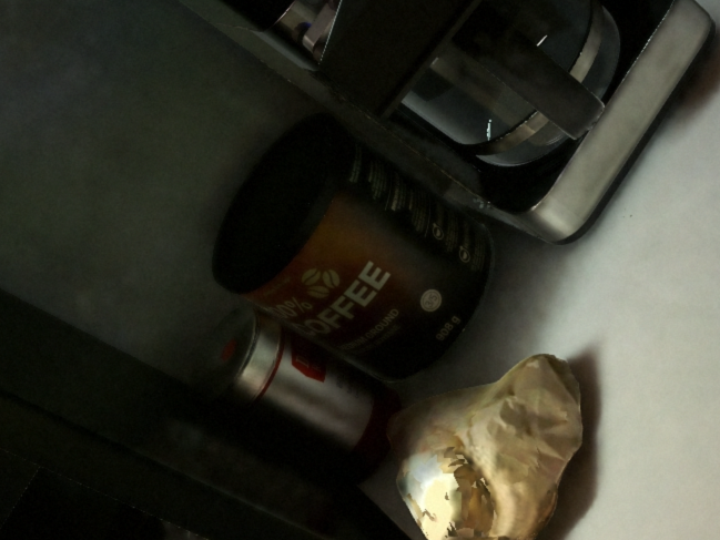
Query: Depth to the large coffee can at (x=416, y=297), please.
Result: 0.762m
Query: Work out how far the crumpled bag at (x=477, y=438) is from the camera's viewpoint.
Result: 0.616m
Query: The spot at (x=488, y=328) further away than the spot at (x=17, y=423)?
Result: Yes
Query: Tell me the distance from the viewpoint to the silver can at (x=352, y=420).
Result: 0.765m
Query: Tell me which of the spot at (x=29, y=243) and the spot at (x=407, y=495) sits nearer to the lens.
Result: The spot at (x=407, y=495)
